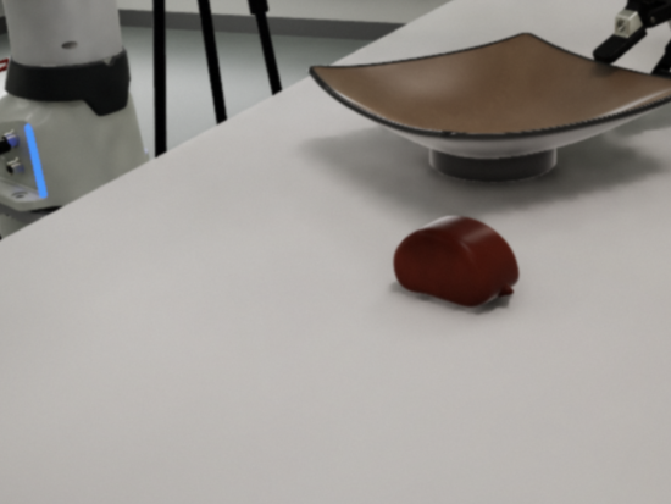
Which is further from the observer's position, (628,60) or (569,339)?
(628,60)

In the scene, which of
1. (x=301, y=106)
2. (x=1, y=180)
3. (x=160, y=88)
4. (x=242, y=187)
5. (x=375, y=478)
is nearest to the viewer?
(x=375, y=478)

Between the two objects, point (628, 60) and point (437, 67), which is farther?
point (628, 60)

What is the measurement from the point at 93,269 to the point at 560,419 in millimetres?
307

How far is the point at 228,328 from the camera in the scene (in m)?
0.573

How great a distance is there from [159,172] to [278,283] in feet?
0.754

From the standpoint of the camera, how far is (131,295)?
24.25 inches

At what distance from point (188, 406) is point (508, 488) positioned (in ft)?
0.507

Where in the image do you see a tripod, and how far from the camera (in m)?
(161,61), 1.951 m

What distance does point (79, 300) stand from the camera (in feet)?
2.012

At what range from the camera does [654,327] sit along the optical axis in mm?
552

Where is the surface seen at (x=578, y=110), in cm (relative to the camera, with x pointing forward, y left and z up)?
(79.4, -17.8, 10.4)

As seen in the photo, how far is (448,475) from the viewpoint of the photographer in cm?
44.3

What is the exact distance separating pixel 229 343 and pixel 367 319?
2.92 inches

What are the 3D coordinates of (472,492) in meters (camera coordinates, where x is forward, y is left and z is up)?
(0.432, -0.054, -0.095)

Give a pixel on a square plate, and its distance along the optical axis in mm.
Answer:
(539, 111), 816 mm

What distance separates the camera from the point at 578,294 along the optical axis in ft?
1.938

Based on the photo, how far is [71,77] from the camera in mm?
1063

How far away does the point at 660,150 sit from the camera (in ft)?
2.649
